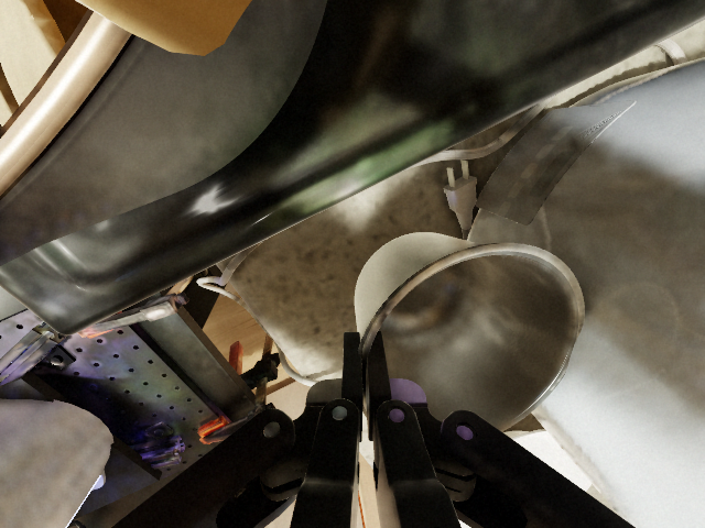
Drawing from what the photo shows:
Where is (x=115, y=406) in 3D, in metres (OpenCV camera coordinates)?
(-0.302, 0.181, 0.363)

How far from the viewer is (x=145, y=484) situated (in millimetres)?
381

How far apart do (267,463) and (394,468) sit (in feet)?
0.104

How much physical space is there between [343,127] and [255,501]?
0.162 meters

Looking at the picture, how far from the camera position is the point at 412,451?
0.237ft

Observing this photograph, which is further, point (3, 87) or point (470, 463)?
point (3, 87)

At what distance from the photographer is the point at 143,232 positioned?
160 mm

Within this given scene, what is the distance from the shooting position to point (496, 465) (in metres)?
0.068

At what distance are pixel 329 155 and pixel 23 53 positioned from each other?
11.6cm

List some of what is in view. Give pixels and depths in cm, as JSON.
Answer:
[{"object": "white cord", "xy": [457, 189], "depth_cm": 20.6}]

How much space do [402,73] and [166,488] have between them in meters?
0.187

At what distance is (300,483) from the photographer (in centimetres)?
8.1

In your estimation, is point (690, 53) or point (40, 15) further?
point (690, 53)

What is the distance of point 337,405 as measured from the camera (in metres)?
0.085

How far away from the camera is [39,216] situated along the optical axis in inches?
1.32

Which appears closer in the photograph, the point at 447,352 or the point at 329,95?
the point at 329,95

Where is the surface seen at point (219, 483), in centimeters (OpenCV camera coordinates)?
(-3.0, 5.0, 6.5)

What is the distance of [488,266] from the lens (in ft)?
0.540
